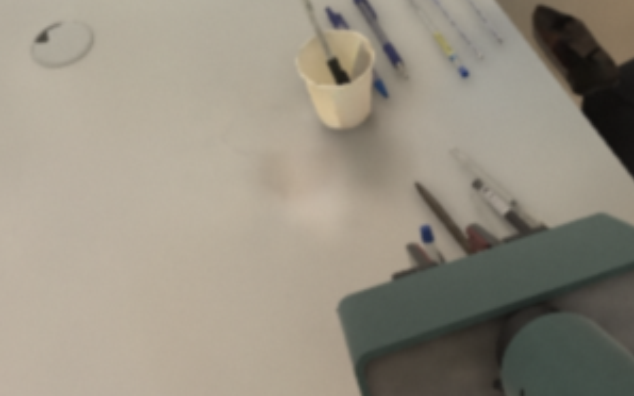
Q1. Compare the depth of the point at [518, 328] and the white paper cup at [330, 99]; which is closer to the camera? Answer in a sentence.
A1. The point at [518, 328] is closest.

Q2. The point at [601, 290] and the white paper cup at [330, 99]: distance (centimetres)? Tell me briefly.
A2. About 41.0 centimetres.

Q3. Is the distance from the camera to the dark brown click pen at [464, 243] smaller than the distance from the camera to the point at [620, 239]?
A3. No

